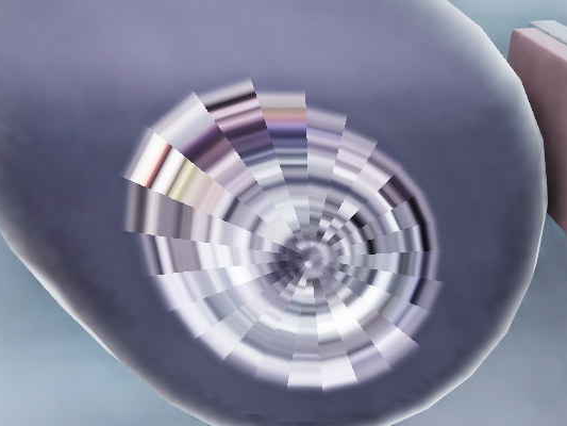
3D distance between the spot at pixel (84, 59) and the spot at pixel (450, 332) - 2in.
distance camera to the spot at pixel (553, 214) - 3in.
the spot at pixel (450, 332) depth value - 3in.
